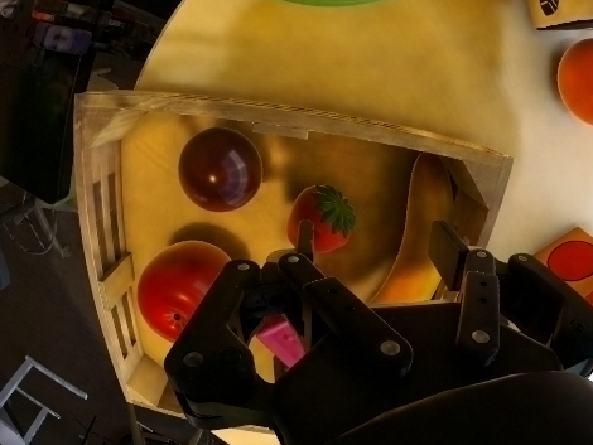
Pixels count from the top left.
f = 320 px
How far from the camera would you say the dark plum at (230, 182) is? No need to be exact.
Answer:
Approximately 7 inches.
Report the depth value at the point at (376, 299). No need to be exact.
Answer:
Approximately 10 inches.
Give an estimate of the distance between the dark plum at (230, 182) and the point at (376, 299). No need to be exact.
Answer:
Approximately 6 inches.
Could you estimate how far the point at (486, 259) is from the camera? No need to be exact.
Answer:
Approximately 5 inches.
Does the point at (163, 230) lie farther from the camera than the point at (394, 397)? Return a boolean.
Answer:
True
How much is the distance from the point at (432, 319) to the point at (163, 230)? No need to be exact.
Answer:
Approximately 9 inches.
